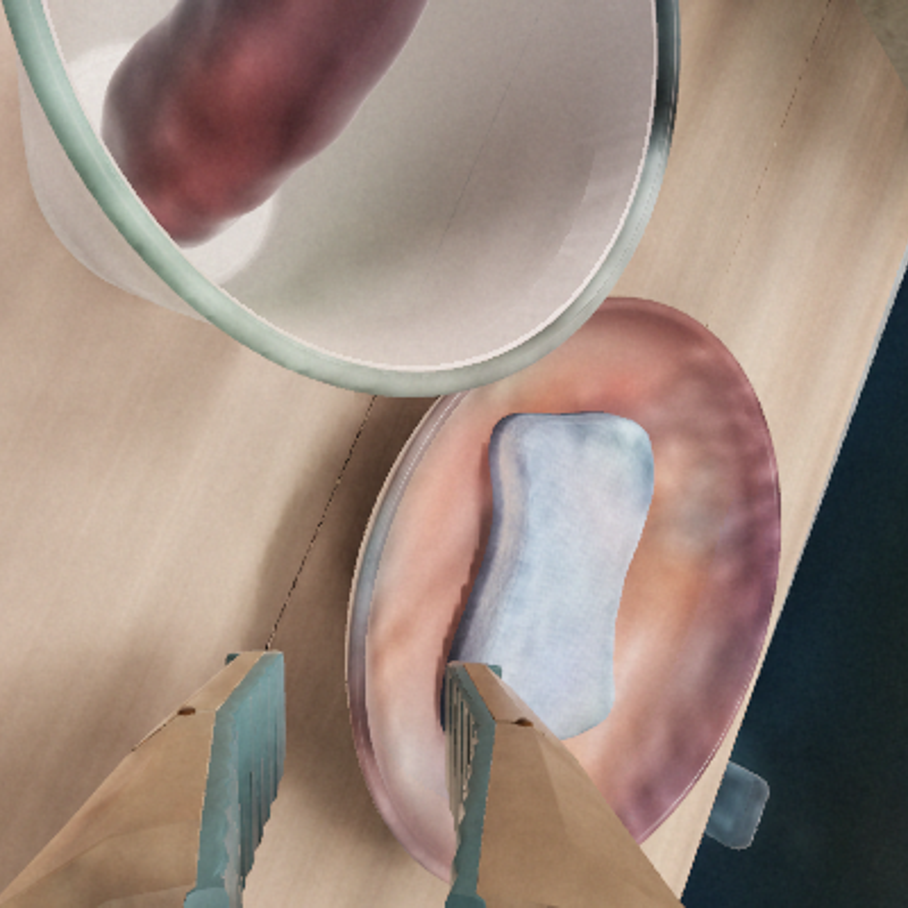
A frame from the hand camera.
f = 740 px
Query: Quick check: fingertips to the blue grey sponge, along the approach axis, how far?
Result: Something like 3.3 inches.
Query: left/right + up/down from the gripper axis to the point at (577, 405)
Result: The alignment correction needed for the point at (577, 405) in the tool frame is 3.0 inches to the right and 2.6 inches up.
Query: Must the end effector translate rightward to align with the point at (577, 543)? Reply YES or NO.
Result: YES.
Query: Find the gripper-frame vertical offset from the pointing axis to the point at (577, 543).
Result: The TCP, moving up or down in the gripper's frame to center on the point at (577, 543), needs to go 0.7 inches up.
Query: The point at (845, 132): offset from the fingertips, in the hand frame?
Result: The move is 9.5 inches to the right, 7.7 inches up and 9.1 inches forward.
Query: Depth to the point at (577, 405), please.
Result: Maybe 11.2 inches.
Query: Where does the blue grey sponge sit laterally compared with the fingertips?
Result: Approximately 2.7 inches to the right.
